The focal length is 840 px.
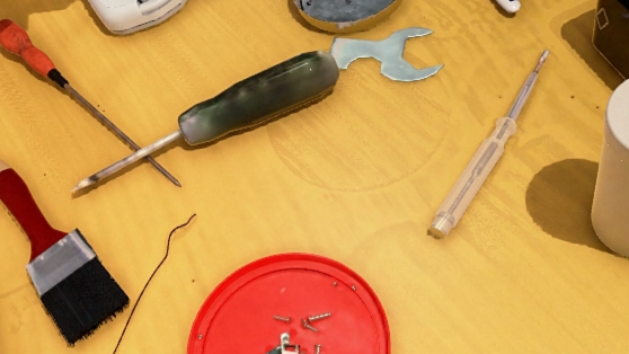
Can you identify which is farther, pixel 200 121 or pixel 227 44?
pixel 227 44

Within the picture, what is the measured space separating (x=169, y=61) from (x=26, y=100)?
0.12 metres

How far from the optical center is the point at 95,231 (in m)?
0.57

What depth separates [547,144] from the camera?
0.54m

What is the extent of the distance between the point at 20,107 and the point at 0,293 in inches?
6.43

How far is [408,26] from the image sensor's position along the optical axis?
61.6 centimetres

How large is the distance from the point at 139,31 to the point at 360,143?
0.723 feet

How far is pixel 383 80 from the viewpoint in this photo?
1.946 feet

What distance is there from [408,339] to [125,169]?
23.8 cm

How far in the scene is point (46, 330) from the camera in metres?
0.53

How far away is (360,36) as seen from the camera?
620mm

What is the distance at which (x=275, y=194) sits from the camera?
557 mm

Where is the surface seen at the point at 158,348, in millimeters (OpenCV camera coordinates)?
(-96, 106, 511)

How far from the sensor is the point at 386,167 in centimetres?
55.3

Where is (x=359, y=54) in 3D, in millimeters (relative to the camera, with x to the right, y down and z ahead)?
(32, -88, 607)

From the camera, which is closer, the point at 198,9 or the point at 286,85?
the point at 286,85
